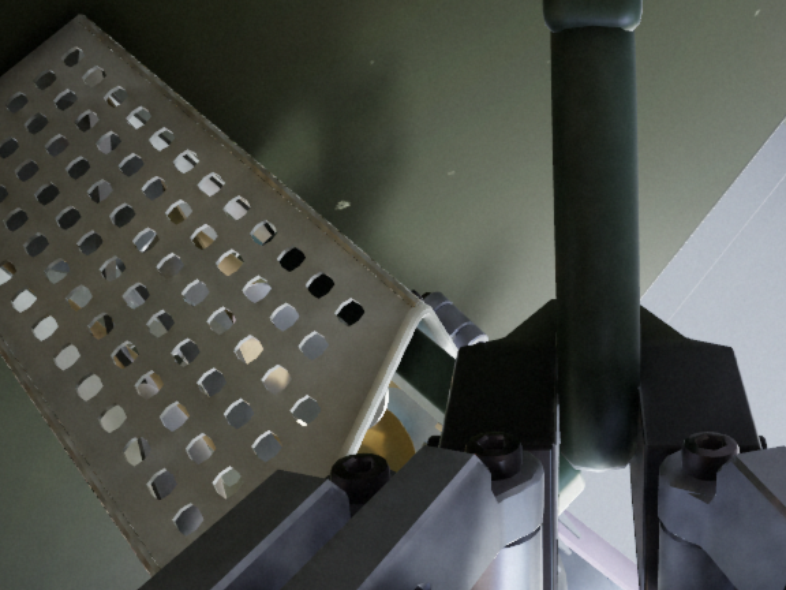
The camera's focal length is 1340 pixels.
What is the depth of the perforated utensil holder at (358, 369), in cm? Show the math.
Real size ≈ 6.9 cm
Edges: (23, 388), (282, 182)
Size in the image = √((282 − 23)² + (388 − 182)²) = 331 px
Distance = focal length × real size ÷ size in the image = 1340 × 6.9 ÷ 331 = 27.9 cm
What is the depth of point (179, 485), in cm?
26.3
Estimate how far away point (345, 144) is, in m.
0.449
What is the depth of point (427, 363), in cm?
27.2
